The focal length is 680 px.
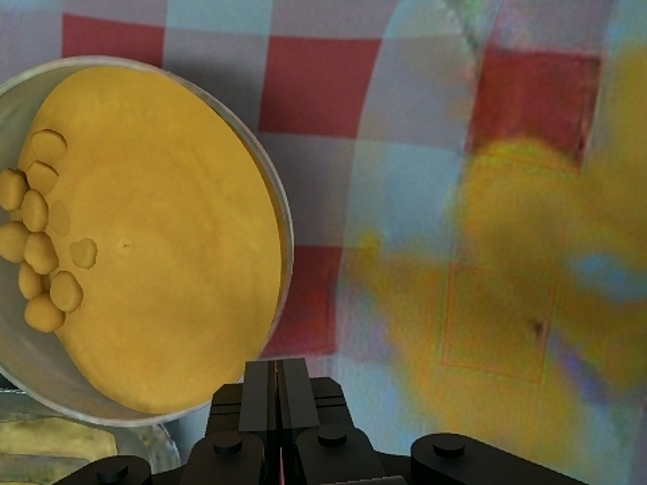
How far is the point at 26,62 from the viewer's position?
0.831ft

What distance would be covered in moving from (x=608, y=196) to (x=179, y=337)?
15.5 cm

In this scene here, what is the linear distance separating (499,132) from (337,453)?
16.4 cm

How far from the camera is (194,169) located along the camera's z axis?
0.20 meters

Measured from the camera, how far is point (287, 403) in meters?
0.13

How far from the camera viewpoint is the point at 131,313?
0.22 meters

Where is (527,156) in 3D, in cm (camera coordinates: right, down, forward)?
(7.2, -3.0, 24.4)

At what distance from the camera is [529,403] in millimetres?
263

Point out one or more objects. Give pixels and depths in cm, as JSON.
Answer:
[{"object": "beige bowl", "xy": [0, 340], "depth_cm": 22.5}]

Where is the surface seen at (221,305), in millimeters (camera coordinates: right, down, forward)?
(-30, 19, 201)

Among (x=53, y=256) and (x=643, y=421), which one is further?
(x=643, y=421)

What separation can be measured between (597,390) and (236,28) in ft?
0.62

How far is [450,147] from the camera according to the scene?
0.25 metres

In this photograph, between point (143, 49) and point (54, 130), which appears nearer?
point (54, 130)

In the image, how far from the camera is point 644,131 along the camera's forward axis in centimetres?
23.9

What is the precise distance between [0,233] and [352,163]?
0.412 ft

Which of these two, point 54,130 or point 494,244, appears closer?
point 54,130

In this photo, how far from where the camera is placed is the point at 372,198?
0.828 ft
